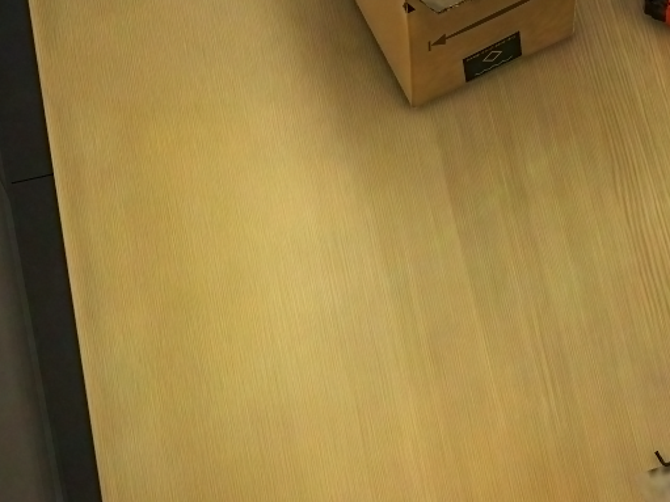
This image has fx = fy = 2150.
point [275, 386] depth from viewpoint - 2.28 meters
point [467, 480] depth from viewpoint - 2.23 meters
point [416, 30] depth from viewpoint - 2.23 meters
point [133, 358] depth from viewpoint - 2.30 meters
